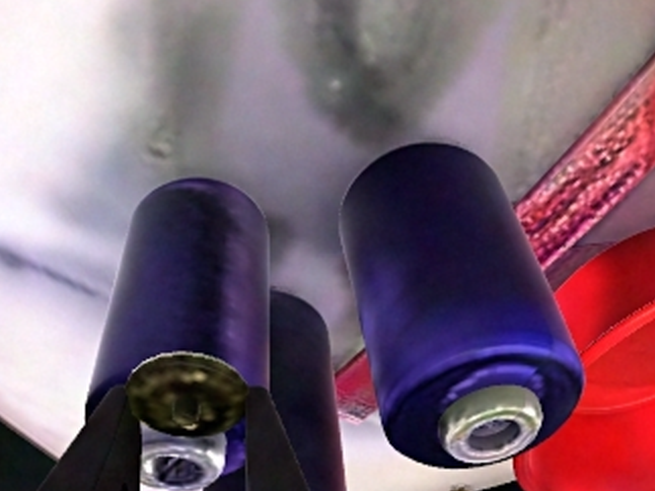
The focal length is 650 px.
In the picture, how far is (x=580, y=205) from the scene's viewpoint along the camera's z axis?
224mm

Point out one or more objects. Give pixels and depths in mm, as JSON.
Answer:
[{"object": "dark purple thread spool", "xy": [428, 313], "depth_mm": 152}, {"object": "metal button", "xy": [165, 404], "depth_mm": 91}]

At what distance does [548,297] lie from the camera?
159mm

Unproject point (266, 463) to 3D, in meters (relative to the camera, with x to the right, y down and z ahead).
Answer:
(-0.007, 0.027, 0.076)

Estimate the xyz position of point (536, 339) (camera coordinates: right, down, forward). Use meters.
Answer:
(0.048, 0.021, 0.141)

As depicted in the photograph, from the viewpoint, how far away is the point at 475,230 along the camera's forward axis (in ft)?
0.555

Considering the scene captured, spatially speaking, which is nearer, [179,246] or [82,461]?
[82,461]

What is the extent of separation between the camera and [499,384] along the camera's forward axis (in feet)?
0.479

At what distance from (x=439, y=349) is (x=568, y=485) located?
183 mm

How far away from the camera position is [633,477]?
0.287 m

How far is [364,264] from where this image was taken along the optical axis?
0.185 meters

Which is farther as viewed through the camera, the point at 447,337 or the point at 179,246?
the point at 179,246

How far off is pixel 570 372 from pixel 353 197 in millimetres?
89

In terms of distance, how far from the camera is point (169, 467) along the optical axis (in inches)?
6.10

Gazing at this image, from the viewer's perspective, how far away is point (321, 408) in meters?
0.207

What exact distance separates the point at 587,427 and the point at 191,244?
229mm

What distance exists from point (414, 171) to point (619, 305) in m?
0.089

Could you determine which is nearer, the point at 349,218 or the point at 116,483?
the point at 116,483
